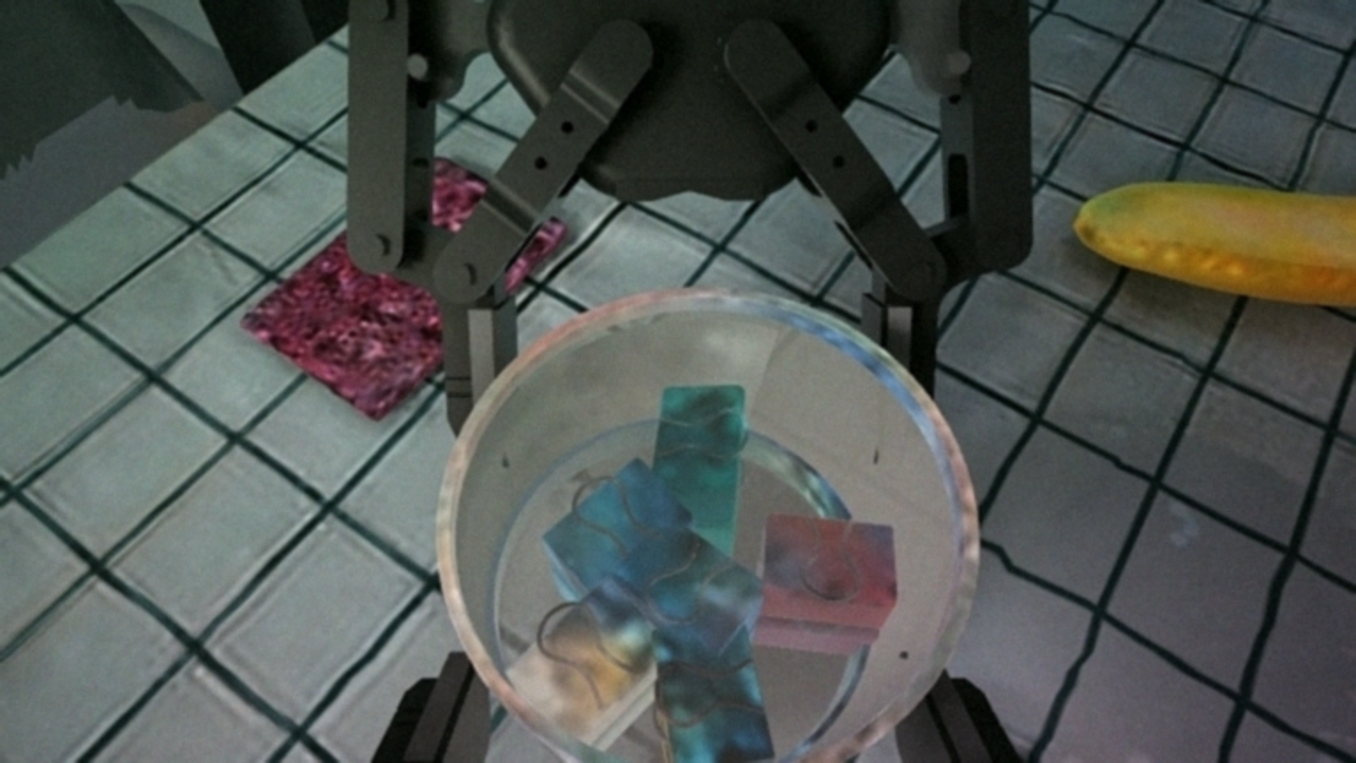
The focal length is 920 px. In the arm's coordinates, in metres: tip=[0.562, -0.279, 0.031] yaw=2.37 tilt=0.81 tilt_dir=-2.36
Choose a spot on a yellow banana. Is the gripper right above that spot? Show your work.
Yellow banana: pixel (1256, 230)
Spot straight below the gripper: (691, 689)
Offset right in the picture ≈ 0.177 m
Offset up in the picture ≈ 0.143 m
Picture right, in the arm's axes = (cos(yaw), sin(yaw)) = (cos(2.37), sin(2.37)) = (-0.717, 0.697)
Picture up, in the arm's axes = (-sin(yaw), cos(yaw)) = (-0.697, -0.717)
Move = offset right × picture right + offset up × picture up = 0.177 × (-0.717, 0.697) + 0.143 × (-0.697, -0.717) = (-0.227, 0.021) m
New position = tip + move = (0.562, -0.279) + (-0.227, 0.021) = (0.335, -0.258) m
Length of the move = √((-0.227)² + 0.021²) = 0.228 m
Lined up (within 0.02 m)? 0.228 ≥ 0.02, so no
